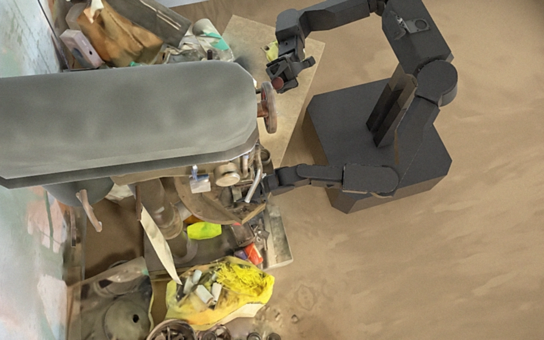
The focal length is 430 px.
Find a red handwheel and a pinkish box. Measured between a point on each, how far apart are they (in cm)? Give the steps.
Red handwheel: at (267, 88), depth ≈ 109.2 cm
Pinkish box: at (93, 61), depth ≈ 190.0 cm
Offset in the image plane ≈ 82.7 cm
Depth offset = 190.0 - 109.2 = 80.8 cm
Total distance = √(offset in the image plane² + depth offset²) = √(82.7² + 80.8²) = 115.6 cm
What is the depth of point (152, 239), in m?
1.19
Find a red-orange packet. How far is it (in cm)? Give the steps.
Position in the image: (252, 249)
Opposite edges: (247, 244), (258, 263)
Apparent span = √((258 - 247)² + (263 - 244)²) = 22 px
Real span ≈ 9.7 cm
Distance = focal length × real span / apparent span = 430 × 9.7 / 22 = 189.6 cm
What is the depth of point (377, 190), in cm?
132.4
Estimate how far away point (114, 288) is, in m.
1.79
